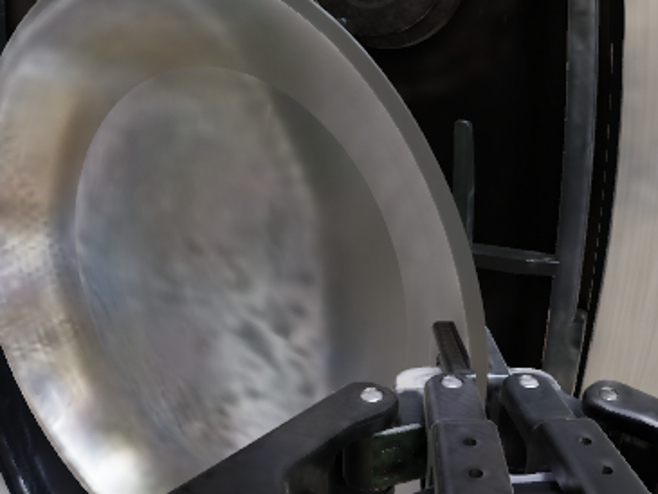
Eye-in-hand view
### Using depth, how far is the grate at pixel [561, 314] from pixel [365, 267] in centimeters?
11.8cm.

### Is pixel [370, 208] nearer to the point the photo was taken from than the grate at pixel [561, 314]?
Yes.

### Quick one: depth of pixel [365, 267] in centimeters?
18.7cm.

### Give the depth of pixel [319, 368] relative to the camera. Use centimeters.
20.8cm.

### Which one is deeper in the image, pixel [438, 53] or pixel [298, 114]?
Pixel [438, 53].

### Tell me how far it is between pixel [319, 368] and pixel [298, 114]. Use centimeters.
9.4cm.

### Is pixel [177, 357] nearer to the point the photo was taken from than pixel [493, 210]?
Yes.

